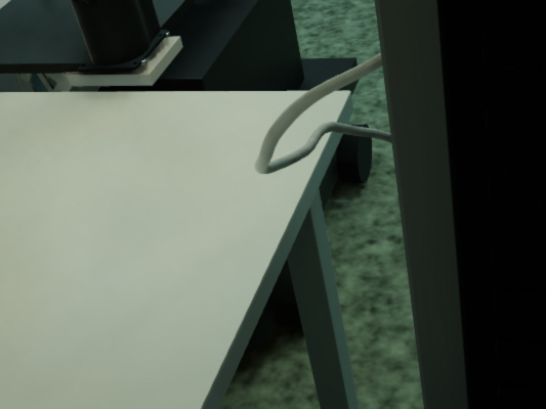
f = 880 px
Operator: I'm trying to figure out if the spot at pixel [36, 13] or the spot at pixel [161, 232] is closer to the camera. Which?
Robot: spot at pixel [161, 232]
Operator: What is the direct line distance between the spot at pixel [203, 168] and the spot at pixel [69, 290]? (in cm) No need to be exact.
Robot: 19
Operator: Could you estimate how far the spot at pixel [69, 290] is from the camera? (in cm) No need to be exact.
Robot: 75
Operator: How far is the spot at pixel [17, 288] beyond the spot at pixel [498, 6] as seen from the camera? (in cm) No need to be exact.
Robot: 46
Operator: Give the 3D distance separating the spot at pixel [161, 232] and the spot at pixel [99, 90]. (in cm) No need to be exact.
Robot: 87
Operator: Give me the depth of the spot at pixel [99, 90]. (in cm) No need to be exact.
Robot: 160
